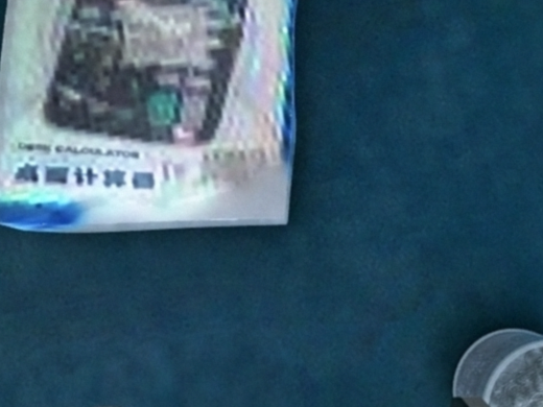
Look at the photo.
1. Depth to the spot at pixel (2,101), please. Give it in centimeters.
23.6
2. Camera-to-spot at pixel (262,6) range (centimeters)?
23.6
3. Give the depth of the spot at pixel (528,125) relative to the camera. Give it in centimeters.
25.6
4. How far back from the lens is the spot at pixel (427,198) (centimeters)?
25.4
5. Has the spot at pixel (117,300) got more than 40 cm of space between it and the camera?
no
